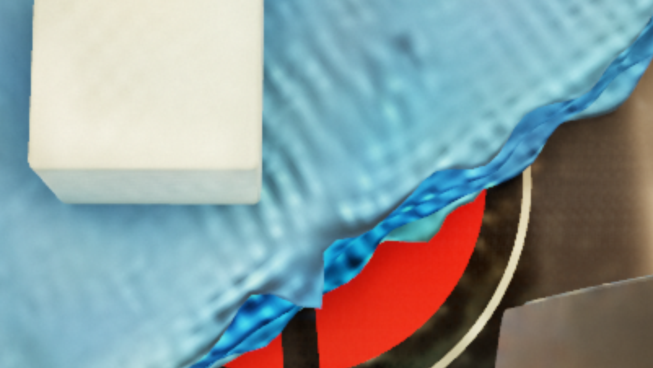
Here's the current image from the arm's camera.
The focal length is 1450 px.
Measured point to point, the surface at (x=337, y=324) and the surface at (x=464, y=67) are 3.5 centimetres apart.
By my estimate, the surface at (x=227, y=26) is 15.3 centimetres from the camera.
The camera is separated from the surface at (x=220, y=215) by 17.3 centimetres.
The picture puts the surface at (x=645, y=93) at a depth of 18.6 centimetres.
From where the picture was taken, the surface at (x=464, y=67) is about 17.6 centimetres away.
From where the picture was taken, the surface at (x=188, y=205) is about 17.3 centimetres away.
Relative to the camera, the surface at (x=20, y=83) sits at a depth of 17.5 centimetres.
